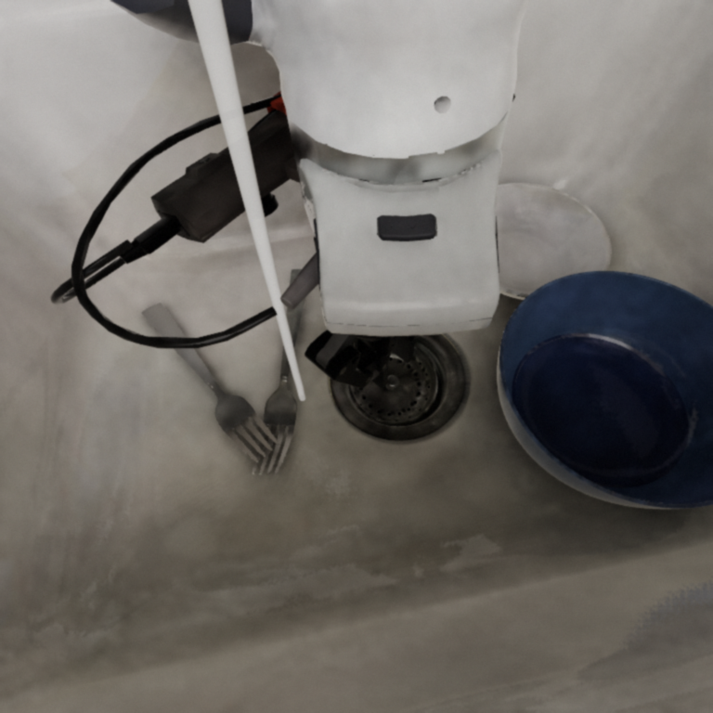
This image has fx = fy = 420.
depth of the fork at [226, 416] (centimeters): 33
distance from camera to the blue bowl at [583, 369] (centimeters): 33
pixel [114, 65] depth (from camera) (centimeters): 28
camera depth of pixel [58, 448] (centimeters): 29
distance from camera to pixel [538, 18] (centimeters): 31
